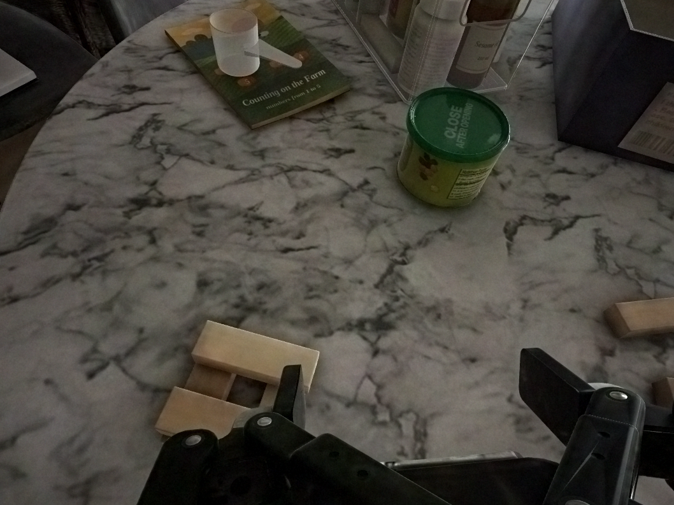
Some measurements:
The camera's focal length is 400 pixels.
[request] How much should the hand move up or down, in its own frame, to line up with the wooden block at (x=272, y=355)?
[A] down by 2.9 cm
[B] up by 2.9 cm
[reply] A
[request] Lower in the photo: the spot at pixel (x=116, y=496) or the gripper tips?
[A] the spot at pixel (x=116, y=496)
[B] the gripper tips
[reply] A
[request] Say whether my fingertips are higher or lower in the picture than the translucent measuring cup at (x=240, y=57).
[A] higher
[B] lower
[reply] B
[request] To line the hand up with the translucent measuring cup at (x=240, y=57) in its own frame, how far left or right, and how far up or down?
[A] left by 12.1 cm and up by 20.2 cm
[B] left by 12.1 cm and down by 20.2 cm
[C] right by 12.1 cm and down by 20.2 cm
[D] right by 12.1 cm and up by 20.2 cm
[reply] A
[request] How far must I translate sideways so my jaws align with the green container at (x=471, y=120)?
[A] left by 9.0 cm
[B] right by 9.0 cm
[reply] B
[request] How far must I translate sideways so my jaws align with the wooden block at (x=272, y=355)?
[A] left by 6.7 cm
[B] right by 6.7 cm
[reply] A
